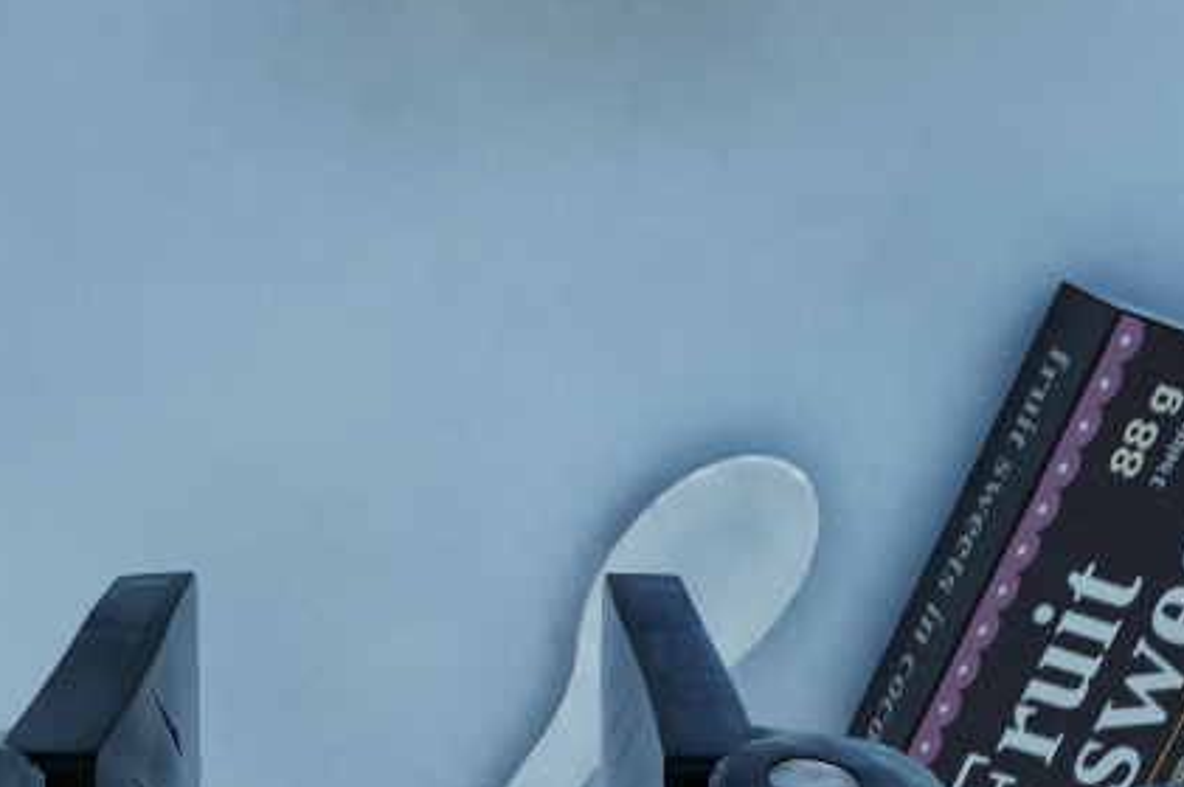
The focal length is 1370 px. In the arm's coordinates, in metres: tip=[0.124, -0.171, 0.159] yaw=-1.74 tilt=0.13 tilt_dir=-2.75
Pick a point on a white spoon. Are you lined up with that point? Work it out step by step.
White spoon: pixel (743, 552)
Going straight down, the gripper lands at: (369, 318)
Offset right in the picture ≈ 0.068 m
Offset up in the picture ≈ -0.044 m
Picture right, in the arm's axes = (cos(yaw), sin(yaw)) = (cos(-1.74), sin(-1.74)) = (-0.168, -0.986)
Picture up, in the arm's axes = (-sin(yaw), cos(yaw)) = (0.986, -0.168)
Move = offset right × picture right + offset up × picture up = 0.068 × (-0.168, -0.986) + (-0.044) × (0.986, -0.168) = (-0.055, -0.060) m
New position = tip + move = (0.124, -0.171) + (-0.055, -0.060) = (0.069, -0.231) m
Length of the move = √((-0.055)² + (-0.060)²) = 0.081 m
Lined up (within 0.02 m)? 0.081 ≥ 0.02, so no
